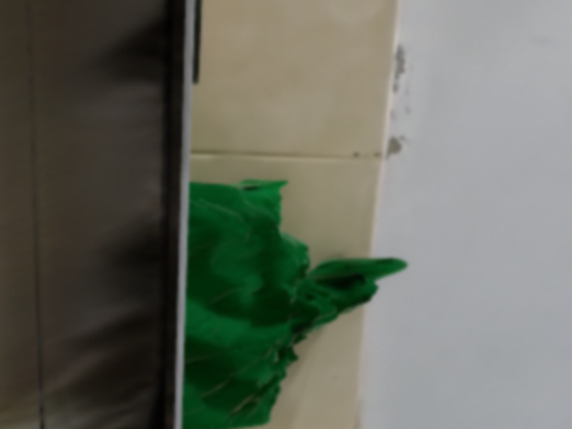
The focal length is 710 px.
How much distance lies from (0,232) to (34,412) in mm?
39

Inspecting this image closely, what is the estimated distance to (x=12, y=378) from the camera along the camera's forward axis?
0.137 meters

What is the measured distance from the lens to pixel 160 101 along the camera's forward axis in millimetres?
129

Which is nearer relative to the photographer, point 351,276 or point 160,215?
point 160,215

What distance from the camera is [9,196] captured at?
0.129 metres

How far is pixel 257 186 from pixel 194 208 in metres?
0.067

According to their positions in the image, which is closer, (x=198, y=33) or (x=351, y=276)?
(x=198, y=33)

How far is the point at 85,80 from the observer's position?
12.6cm

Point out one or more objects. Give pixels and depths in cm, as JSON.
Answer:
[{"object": "black cover plate", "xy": [181, 0], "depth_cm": 6.1}]

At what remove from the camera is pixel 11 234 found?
0.131m

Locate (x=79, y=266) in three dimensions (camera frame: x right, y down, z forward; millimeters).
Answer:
(-40, 10, 134)

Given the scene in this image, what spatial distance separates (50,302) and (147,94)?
1.75 inches

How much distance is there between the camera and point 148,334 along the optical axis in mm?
138

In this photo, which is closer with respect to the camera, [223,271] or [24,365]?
[24,365]

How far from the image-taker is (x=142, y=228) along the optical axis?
13.4 centimetres

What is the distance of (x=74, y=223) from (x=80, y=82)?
26 mm

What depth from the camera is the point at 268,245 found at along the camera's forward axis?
1.980 feet

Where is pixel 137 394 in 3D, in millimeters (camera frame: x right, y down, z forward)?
(-30, 37, 141)
